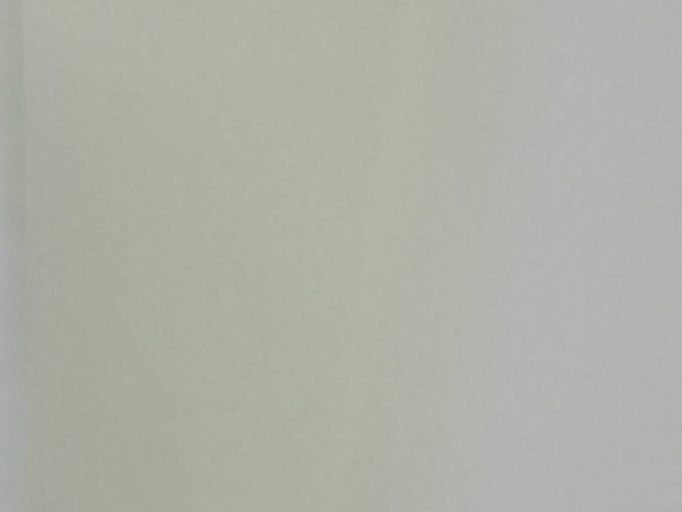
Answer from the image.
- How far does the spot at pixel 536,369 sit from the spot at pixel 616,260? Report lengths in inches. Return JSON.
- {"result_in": 0.4}
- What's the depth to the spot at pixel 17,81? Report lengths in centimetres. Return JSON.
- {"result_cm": 8.1}
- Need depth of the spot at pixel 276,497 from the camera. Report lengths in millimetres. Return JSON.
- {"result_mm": 96}
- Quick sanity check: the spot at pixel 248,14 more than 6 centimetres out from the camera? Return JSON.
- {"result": true}
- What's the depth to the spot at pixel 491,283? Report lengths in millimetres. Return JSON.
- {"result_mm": 109}
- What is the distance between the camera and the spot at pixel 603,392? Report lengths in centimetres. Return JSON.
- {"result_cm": 11.9}
